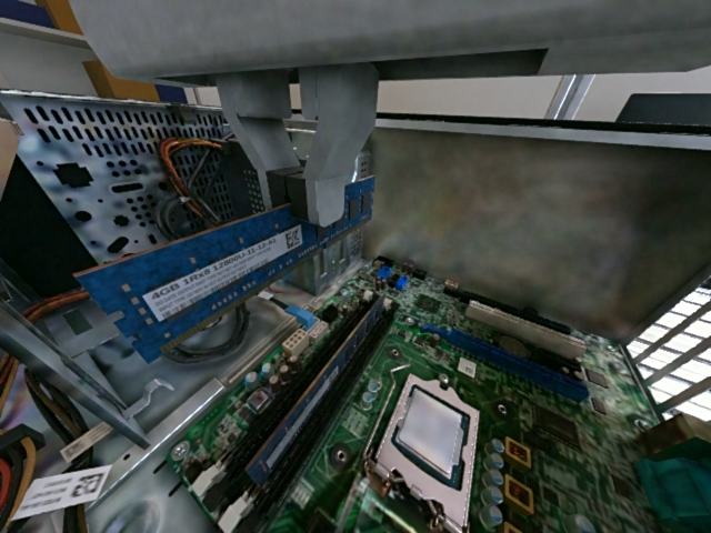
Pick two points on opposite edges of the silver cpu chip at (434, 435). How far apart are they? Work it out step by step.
Physical size ≈ 3.7 cm
Endpoints: (418, 464), (451, 407)
Apparent size = √((451 - 418)² + (464 - 407)²) = 66 px
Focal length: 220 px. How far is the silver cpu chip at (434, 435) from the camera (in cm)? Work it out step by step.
Distance from the camera = focal length × physical size / apparent size = 220 × 3.7 / 66 = 12.3 cm
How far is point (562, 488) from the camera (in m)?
0.112
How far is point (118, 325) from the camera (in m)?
0.051
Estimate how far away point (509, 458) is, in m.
0.117
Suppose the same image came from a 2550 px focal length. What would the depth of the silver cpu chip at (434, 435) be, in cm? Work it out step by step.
Distance from the camera = focal length × physical size / apparent size = 2550 × 3.7 / 66 = 143.0 cm
